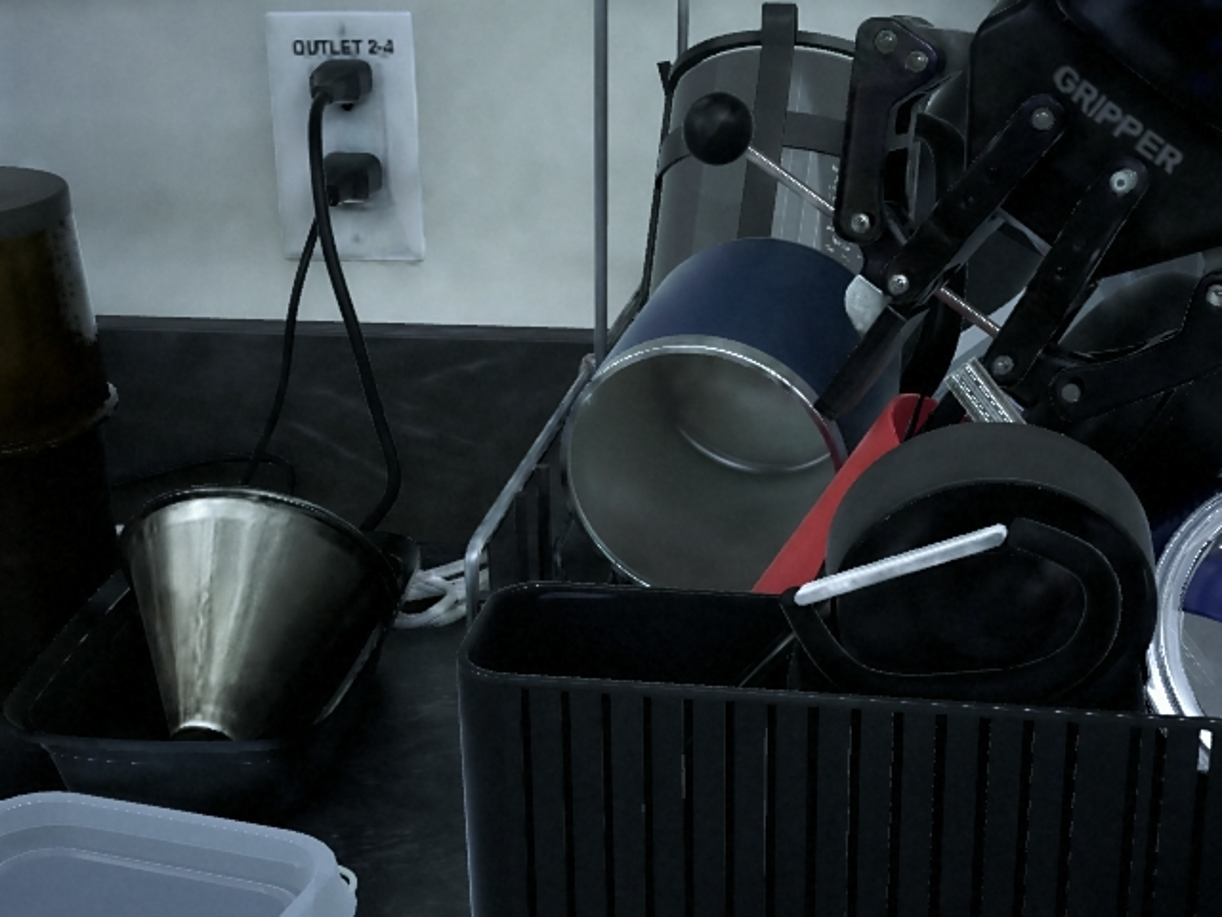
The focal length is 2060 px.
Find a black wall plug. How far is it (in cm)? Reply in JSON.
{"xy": [352, 184], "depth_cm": 93.7}
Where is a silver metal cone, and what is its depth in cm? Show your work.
Pixel: (235, 612)
Endpoints: (145, 634), (389, 564)
Size in the image = sqrt((389 - 145)^2 + (634 - 564)^2) = 254 px
True size ≈ 9.8 cm
Depth = focal length * true size / size in the image = 2060 * 9.8 / 254 = 79.5 cm
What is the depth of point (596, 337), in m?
0.70
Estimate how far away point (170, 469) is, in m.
1.01
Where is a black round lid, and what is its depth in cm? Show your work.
Pixel: (909, 583)
Endpoints: (825, 552), (1154, 572)
Size in the image = sqrt((1154 - 825)^2 + (572 - 552)^2) = 330 px
True size ≈ 7.8 cm
Depth = focal length * true size / size in the image = 2060 * 7.8 / 330 = 48.7 cm
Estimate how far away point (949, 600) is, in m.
0.50
